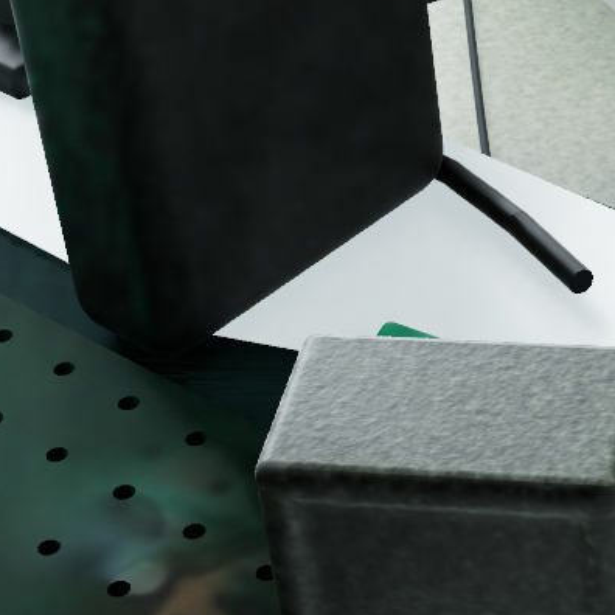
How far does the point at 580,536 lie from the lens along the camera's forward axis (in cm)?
35.4

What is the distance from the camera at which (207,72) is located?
695mm

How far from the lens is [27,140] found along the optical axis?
0.84m

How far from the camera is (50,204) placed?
2.643 ft

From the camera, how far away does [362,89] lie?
741 mm

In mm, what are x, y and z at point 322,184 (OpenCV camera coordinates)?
(4, -34, 743)

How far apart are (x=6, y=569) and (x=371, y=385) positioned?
305 millimetres

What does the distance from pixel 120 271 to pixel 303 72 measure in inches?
2.82

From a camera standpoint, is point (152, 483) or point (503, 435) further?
point (152, 483)

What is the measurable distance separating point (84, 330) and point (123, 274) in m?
0.04

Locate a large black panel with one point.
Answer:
(205,69)

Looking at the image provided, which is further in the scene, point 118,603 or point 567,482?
point 118,603

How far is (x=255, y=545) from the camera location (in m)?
0.66

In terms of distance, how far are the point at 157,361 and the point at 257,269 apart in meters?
0.04

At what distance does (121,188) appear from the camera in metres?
0.70

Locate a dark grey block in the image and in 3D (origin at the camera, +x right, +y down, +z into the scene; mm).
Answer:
(522, 497), at (28, 25, 351)

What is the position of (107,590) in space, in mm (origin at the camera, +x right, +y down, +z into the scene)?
(-48, 68, 650)

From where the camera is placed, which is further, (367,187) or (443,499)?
(367,187)

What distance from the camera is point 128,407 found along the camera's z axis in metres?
0.71
